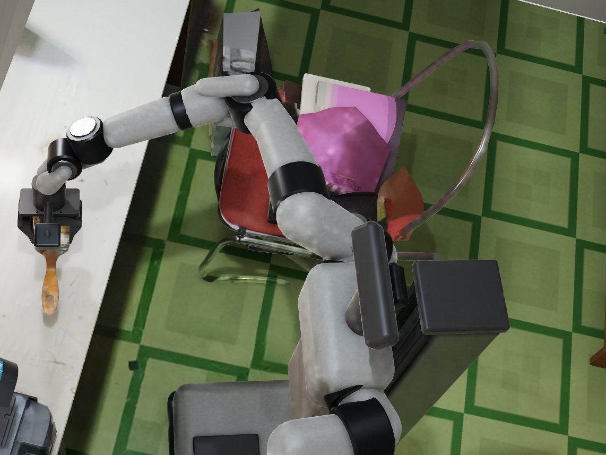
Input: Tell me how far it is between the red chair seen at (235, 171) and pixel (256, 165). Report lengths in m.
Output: 0.05
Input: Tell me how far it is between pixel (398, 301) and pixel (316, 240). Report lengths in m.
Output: 0.19
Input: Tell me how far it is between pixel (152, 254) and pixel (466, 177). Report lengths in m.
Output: 0.96
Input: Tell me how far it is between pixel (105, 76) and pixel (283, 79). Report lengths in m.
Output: 1.00
